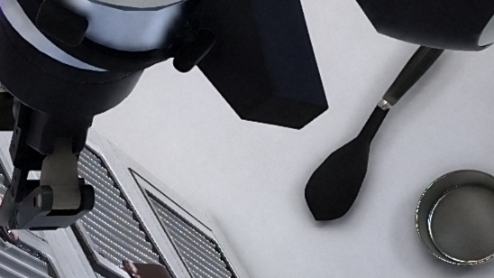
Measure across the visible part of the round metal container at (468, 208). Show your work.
True size ~ 9.1 cm
Edge pixels: (466, 169), (466, 265)
Apparent size = 265 - 169 = 96 px
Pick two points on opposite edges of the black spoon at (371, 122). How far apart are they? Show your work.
True size ~ 19.7 cm
Edge pixels: (314, 218), (414, 51)
Apparent size = sqrt((414 - 314)**2 + (218 - 51)**2) = 195 px
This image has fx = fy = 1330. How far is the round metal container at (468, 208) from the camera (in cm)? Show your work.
Depth = focal length * true size / apparent size = 1330 * 9.1 / 96 = 126.1 cm
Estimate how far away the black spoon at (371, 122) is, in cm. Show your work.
Depth = focal length * true size / apparent size = 1330 * 19.7 / 195 = 134.4 cm
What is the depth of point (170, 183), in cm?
145.2
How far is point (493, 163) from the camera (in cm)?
129.9
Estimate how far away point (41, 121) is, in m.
0.602
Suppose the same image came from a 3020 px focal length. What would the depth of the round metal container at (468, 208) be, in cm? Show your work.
Depth = focal length * true size / apparent size = 3020 * 9.1 / 96 = 286.3 cm
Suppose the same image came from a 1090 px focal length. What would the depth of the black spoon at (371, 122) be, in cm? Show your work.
Depth = focal length * true size / apparent size = 1090 * 19.7 / 195 = 110.1 cm
